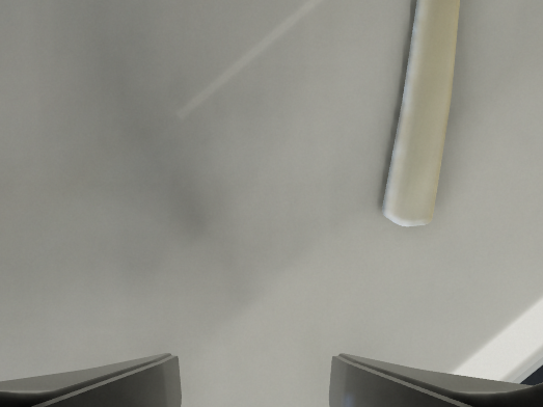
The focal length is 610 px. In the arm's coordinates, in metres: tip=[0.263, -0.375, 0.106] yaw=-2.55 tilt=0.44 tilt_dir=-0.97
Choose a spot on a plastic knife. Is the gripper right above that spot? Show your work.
Plastic knife: at (443, 4)
Where the gripper would land: (255, 319)
Error right in the image ~ 0.042 m
Error up in the image ~ 0.074 m
Image right, in the arm's axes = (cos(yaw), sin(yaw)) = (cos(-2.55), sin(-2.55)) = (-0.830, -0.558)
Image up, in the arm's axes = (-sin(yaw), cos(yaw)) = (0.558, -0.830)
Move = error right * image right + error up * image up = 0.042 * (-0.830, -0.558) + 0.074 * (0.558, -0.830) = (0.006, -0.085) m
New position = tip + move = (0.263, -0.375) + (0.006, -0.085) = (0.269, -0.460) m
Distance to move = sqrt(0.006**2 + (-0.085)**2) = 0.085 m
Lined up (within 0.02 m)? 0.085 >= 0.02, so no
